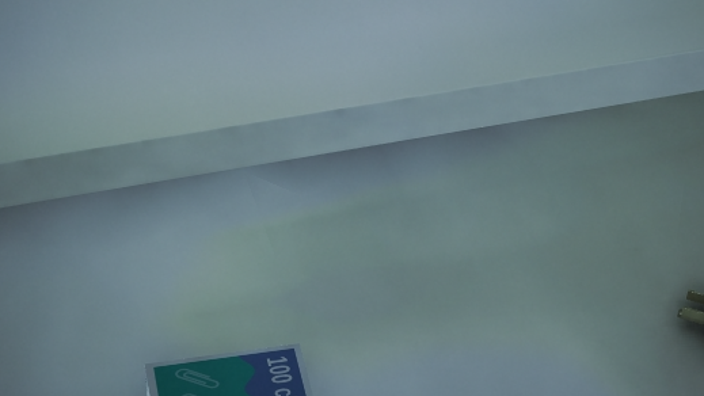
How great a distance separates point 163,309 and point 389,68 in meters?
0.328

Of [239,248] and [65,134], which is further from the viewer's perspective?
[239,248]

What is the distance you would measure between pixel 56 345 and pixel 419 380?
18.2cm

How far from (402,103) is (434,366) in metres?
0.302

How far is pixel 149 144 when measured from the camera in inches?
22.63

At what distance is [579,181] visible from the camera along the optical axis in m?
0.982

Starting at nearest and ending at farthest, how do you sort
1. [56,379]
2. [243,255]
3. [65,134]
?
[65,134]
[56,379]
[243,255]

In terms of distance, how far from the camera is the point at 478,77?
602mm

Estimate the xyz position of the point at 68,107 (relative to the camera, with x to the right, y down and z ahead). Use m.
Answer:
(-0.094, -0.030, 0.585)

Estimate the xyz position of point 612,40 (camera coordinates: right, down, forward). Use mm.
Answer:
(92, -56, 621)

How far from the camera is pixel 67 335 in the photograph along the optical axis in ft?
2.895

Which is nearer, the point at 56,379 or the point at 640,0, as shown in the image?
the point at 640,0

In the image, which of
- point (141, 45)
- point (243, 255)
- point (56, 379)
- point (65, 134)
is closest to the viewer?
point (65, 134)

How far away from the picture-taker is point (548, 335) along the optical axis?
89.0 cm

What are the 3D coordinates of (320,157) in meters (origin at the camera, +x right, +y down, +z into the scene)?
(-0.018, -0.023, 0.992)

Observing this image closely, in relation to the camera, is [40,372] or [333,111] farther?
[40,372]

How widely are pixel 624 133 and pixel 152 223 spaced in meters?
0.278

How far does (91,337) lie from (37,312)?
34 millimetres

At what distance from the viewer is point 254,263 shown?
0.925 m

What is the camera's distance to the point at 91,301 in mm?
901

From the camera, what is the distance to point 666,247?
0.942 m

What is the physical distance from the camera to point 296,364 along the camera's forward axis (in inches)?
31.16

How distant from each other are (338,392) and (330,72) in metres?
0.290
